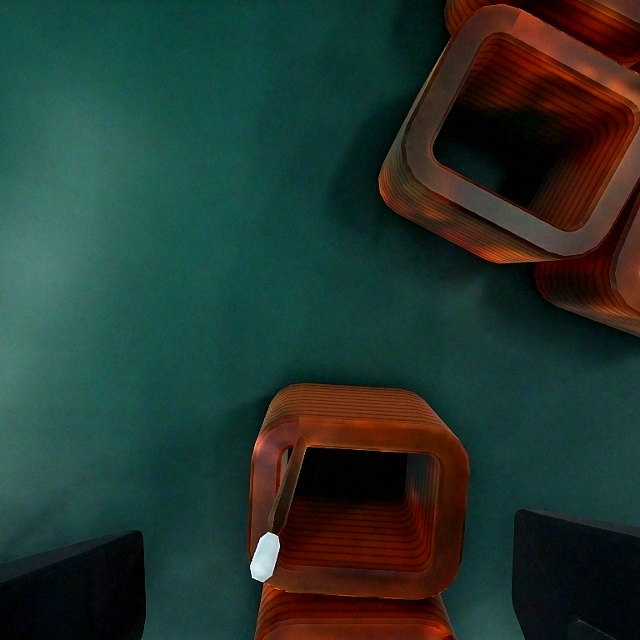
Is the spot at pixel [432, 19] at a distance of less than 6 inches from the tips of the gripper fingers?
Yes
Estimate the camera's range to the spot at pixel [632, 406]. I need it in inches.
About 3.4 inches
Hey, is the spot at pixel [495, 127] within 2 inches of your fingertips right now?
No
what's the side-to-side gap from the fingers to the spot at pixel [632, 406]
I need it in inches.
2.2 inches to the right
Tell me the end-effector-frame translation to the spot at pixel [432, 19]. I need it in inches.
0.7 inches to the right, 3.3 inches up, 0.8 inches forward
